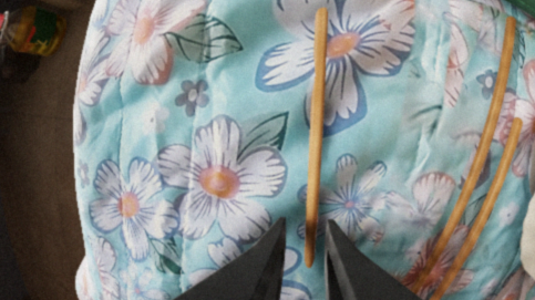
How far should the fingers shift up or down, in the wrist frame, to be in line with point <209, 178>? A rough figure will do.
Point <209, 178> is 2 cm up.
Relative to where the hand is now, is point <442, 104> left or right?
Hmm, right.
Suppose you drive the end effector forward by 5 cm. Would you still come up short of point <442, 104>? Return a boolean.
False
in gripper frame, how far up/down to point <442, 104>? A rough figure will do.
The gripper should go 6 cm up.
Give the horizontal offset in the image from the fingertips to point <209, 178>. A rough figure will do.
That's 5 cm to the left.
